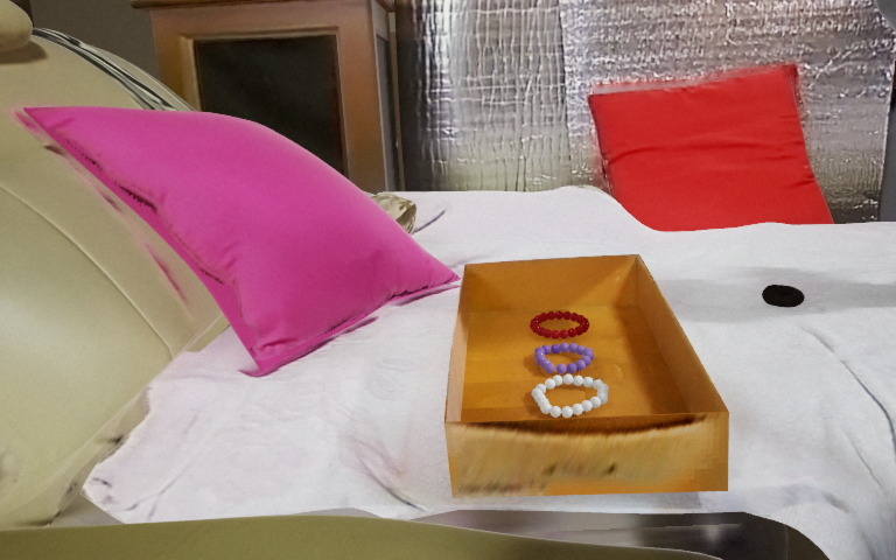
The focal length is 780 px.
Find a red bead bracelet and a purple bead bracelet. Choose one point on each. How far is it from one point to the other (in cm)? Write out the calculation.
Red bead bracelet: at (552, 334), depth ≈ 82.0 cm
Purple bead bracelet: at (540, 358), depth ≈ 76.0 cm
Difference across the image ≈ 2.8 cm
Depth difference = 82.0 - 76.0 = 6.0 cm
Total distance = √(difference across the image² + depth difference²) = √(2.8² + 6.0²) = 6.6 cm
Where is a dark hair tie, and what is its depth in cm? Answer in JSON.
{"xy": [789, 294], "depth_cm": 93.1}
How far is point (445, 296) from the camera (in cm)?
104.5
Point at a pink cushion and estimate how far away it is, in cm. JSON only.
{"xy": [221, 216], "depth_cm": 84.0}
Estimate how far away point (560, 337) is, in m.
0.83
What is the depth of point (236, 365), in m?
0.83
